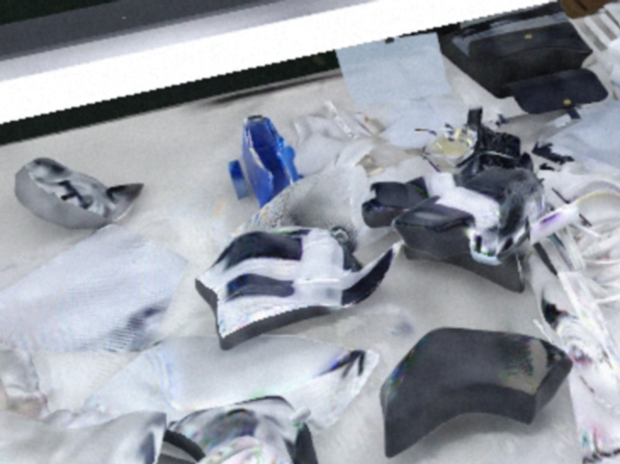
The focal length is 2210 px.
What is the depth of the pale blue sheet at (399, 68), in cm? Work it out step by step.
Physical span ≈ 20.4 cm
Endpoints: (343, 77), (443, 61)
Span in the image = √((443 − 343)² + (77 − 61)²) = 101 px
Distance from the camera = focal length × physical span / span in the image = 2210 × 20.4 / 101 = 446.4 cm
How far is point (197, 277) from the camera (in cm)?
386.4
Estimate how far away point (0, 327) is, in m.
3.865
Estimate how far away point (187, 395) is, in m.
3.706
